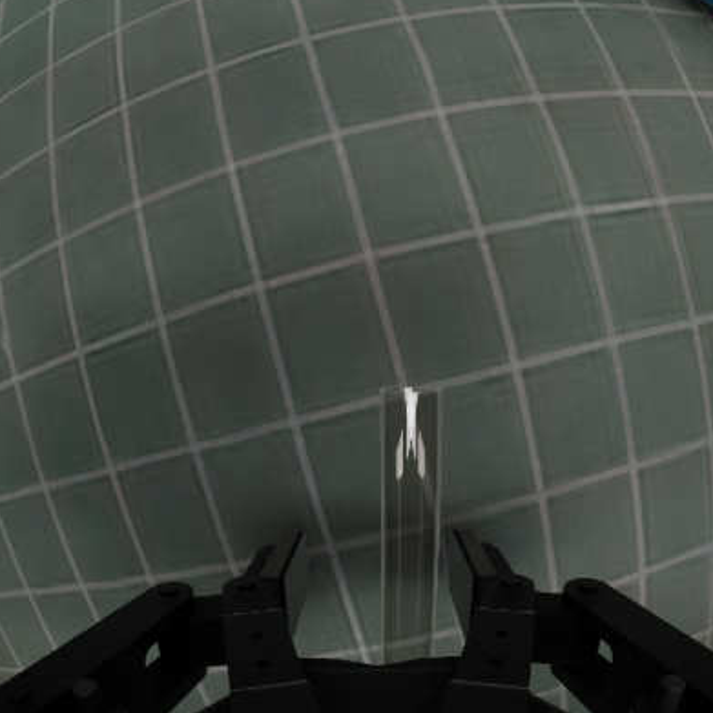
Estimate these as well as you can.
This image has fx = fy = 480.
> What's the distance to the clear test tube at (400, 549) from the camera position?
13.8 cm
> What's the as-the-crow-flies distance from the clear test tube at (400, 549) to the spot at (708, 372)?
13.5 cm
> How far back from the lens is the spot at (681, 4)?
14.6 cm
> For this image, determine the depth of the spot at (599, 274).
15.1 cm
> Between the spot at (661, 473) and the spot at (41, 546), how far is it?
26.0 cm
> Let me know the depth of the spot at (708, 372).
14.9 cm
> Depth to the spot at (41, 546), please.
16.6 cm
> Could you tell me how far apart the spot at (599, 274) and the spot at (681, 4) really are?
15.7 cm
